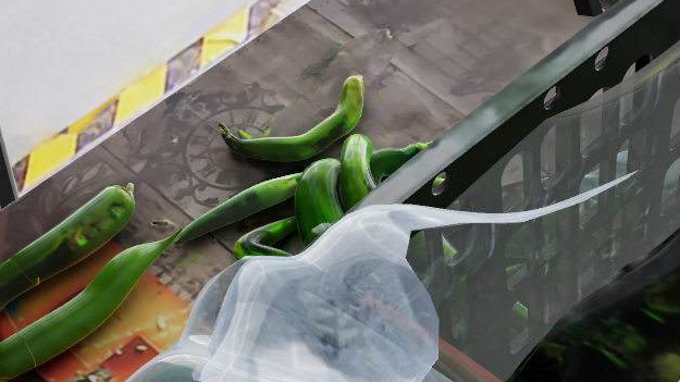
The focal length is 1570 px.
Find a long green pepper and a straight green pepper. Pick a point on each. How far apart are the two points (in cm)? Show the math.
Long green pepper: at (126, 273), depth ≈ 96.9 cm
Straight green pepper: at (52, 246), depth ≈ 98.2 cm
Difference across the image ≈ 5.1 cm
Depth difference = 98.2 − 96.9 = 1.3 cm
Straight-line distance = √(difference across the image² + depth difference²) = √(5.1² + 1.3²) = 5.3 cm
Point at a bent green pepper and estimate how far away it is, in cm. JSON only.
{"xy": [353, 88], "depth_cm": 107.2}
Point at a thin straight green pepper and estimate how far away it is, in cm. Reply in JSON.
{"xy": [249, 205], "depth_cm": 101.5}
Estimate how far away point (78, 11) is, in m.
2.212
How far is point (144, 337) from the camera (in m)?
0.967
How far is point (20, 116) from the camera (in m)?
2.088
